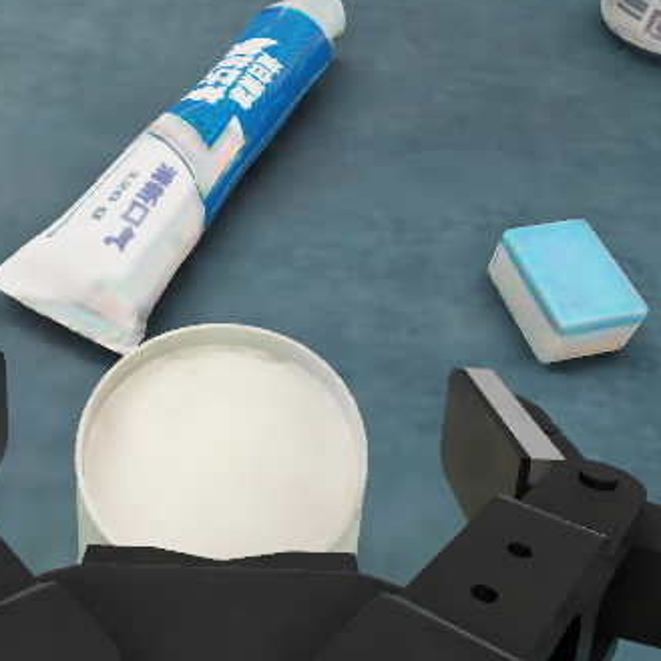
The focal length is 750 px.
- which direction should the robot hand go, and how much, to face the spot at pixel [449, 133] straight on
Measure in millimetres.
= right by 93 / up by 35
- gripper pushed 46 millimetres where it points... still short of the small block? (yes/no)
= Yes.
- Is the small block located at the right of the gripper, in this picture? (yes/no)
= Yes.
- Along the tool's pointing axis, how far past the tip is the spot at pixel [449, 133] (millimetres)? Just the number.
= 189
